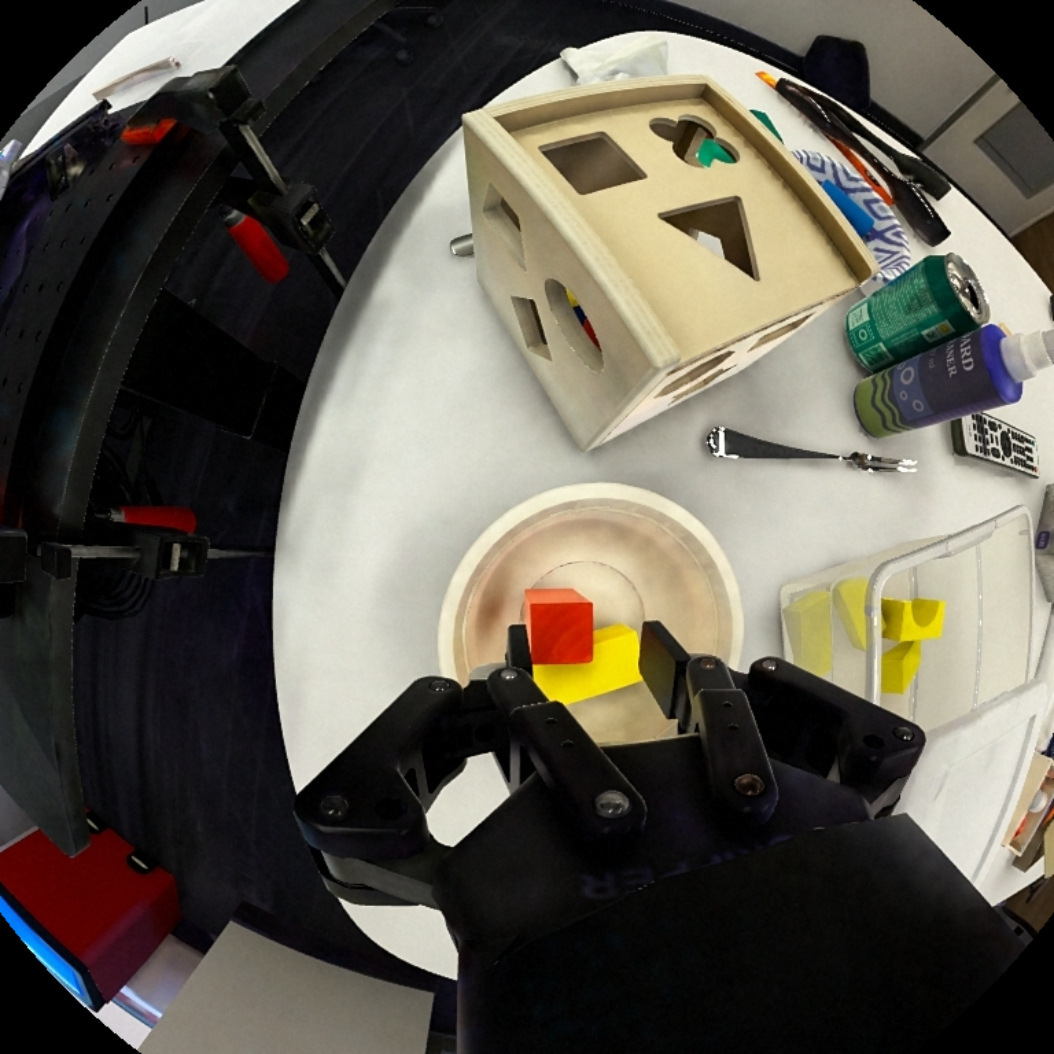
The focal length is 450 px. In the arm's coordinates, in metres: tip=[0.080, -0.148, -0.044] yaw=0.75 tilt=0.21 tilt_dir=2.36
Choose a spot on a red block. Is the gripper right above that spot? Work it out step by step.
Red block: at (559, 625)
Going straight down, the gripper lands at: (570, 627)
Gap right in the image: about -0.005 m
Gap up in the image: about 0.001 m
Image right, in the arm's axes = (cos(yaw), sin(yaw)) = (cos(0.75), sin(0.75)) = (0.732, 0.682)
Image up, in the arm's axes = (-sin(yaw), cos(yaw)) = (-0.682, 0.732)
Move = gap right * image right + gap up * image up = -0.005 * (0.732, 0.682) + 0.001 * (-0.682, 0.732) = (-0.004, -0.003) m
Target = tip + move = (0.080, -0.148) + (-0.004, -0.003) = (0.076, -0.151) m
Length of the move = sqrt((-0.004)^2 + (-0.003)^2) = 0.005 m
Lined up (within 0.02 m)? 0.005 < 0.02, so yes
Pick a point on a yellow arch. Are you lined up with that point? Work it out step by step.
Yellow arch: at (907, 625)
Going straight down, the gripper lands at: (570, 627)
Gap right in the image: about 0.262 m
Gap up in the image: about -0.028 m
Image right, in the arm's axes = (cos(yaw), sin(yaw)) = (cos(0.75), sin(0.75)) = (0.732, 0.682)
Image up, in the arm's axes = (-sin(yaw), cos(yaw)) = (-0.682, 0.732)
Move = gap right * image right + gap up * image up = 0.262 * (0.732, 0.682) + (-0.028) * (-0.682, 0.732) = (0.211, 0.158) m
Target = tip + move = (0.080, -0.148) + (0.211, 0.158) = (0.291, 0.010) m
Length of the move = sqrt(0.211^2 + 0.158^2) = 0.264 m
Lined up (within 0.02 m)? 0.264 >= 0.02, so no
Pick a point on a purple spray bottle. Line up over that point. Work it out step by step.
Purple spray bottle: at (966, 368)
Going straight down, the gripper lands at: (570, 627)
Gap right in the image: about 0.241 m
Gap up in the image: about 0.137 m
Image right, in the arm's axes = (cos(yaw), sin(yaw)) = (cos(0.75), sin(0.75)) = (0.732, 0.682)
Image up, in the arm's axes = (-sin(yaw), cos(yaw)) = (-0.682, 0.732)
Move = gap right * image right + gap up * image up = 0.241 * (0.732, 0.682) + 0.137 * (-0.682, 0.732) = (0.083, 0.265) m
Target = tip + move = (0.080, -0.148) + (0.083, 0.265) = (0.163, 0.117) m
Length of the move = sqrt(0.083^2 + 0.265^2) = 0.278 m
Lined up already (within 0.02 m)? 0.278 >= 0.02, so no
